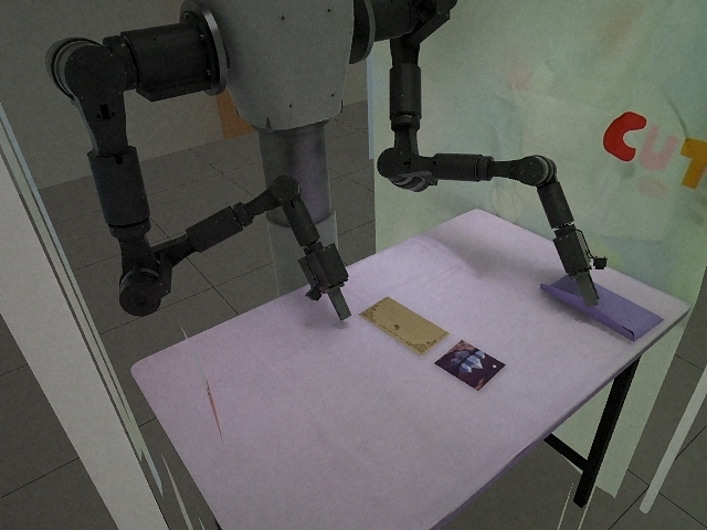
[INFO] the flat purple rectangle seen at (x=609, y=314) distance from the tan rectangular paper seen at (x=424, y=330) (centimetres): 38.4
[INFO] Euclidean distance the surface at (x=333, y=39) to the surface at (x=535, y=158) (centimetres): 47.1
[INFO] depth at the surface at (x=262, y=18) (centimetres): 96.3
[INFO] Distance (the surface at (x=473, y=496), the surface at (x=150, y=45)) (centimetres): 92.2
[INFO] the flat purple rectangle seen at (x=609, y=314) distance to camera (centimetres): 108.3
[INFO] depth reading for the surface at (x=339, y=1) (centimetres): 104.0
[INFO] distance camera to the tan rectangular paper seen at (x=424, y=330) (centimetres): 107.6
